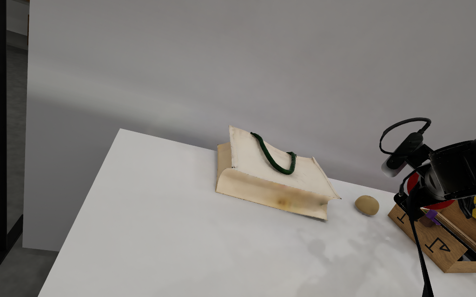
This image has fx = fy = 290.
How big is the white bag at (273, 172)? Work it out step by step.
True size ≈ 34.4 cm
Edges: (217, 157), (334, 189)
Apparent size = √((334 - 217)² + (189 - 157)²) = 121 px
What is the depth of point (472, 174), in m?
0.35
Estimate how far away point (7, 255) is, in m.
1.15
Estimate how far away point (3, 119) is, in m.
0.89
